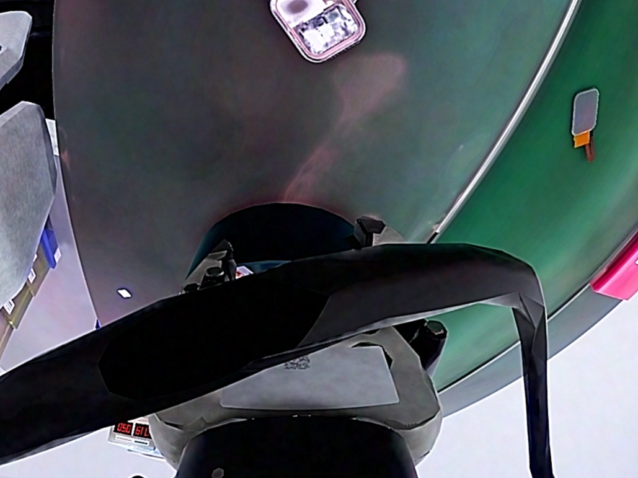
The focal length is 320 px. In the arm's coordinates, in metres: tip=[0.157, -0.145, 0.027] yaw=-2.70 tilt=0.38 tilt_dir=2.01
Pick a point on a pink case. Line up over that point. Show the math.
Pink case: at (332, 19)
Going straight down, the gripper lands at: (290, 176)
Gap right in the image ≈ 0.021 m
Gap up in the image ≈ 0.117 m
Image right, in the arm's axes = (cos(yaw), sin(yaw)) = (cos(-2.70), sin(-2.70)) = (-0.904, -0.427)
Image up, in the arm's axes = (-sin(yaw), cos(yaw)) = (0.427, -0.904)
Move = gap right × image right + gap up × image up = 0.021 × (-0.904, -0.427) + 0.117 × (0.427, -0.904) = (0.031, -0.115) m
Goal = tip + move = (0.157, -0.145) + (0.031, -0.115) = (0.188, -0.260) m
Distance to move = √(0.031² + (-0.115)²) = 0.119 m
Lined up before moving (within 0.02 m)? 0.119 ≥ 0.02, so no
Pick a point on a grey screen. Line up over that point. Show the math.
Grey screen: at (587, 118)
Going straight down, the gripper lands at: (290, 176)
Gap right in the image ≈ 0.271 m
Gap up in the image ≈ 0.075 m
Image right, in the arm's axes = (cos(yaw), sin(yaw)) = (cos(-2.70), sin(-2.70)) = (-0.904, -0.427)
Image up, in the arm's axes = (-sin(yaw), cos(yaw)) = (0.427, -0.904)
Move = gap right × image right + gap up × image up = 0.271 × (-0.904, -0.427) + 0.075 × (0.427, -0.904) = (-0.213, -0.184) m
Goal = tip + move = (0.157, -0.145) + (-0.213, -0.184) = (-0.056, -0.329) m
Distance to move = √((-0.213)² + (-0.184)²) = 0.281 m
Lined up before moving (within 0.02 m)? 0.281 ≥ 0.02, so no
